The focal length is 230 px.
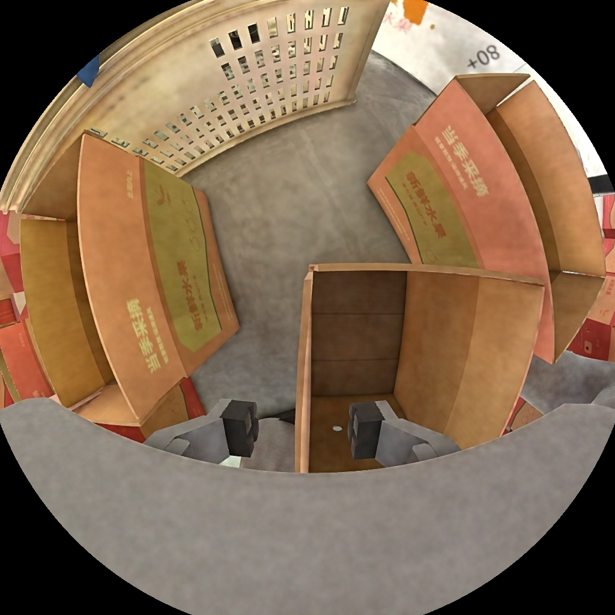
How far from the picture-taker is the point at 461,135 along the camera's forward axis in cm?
11.1

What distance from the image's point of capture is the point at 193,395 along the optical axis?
1.365ft

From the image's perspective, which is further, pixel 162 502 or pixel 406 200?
pixel 406 200

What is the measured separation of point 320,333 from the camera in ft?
1.298

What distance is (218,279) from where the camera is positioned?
1.160 feet

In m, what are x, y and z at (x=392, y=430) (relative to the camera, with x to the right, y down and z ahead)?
(0.027, 0.040, 0.062)

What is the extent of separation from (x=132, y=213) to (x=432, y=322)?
38.4 centimetres

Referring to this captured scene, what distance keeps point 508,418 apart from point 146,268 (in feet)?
1.173

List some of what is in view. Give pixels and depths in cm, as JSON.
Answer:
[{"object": "cardboard box", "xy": [132, 243], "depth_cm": 16.1}]

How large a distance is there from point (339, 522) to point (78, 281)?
38.6 cm

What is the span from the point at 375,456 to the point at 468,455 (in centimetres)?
4.4

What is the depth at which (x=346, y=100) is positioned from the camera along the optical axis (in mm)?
293

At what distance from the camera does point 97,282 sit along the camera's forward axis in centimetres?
11.7

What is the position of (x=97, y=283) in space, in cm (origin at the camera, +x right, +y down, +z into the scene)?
(-15.7, -1.8, 11.7)

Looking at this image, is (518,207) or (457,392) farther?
(457,392)

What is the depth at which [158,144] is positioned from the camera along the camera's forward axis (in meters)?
0.223

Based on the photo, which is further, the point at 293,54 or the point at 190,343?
the point at 293,54

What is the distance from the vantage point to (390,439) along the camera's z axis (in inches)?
2.47
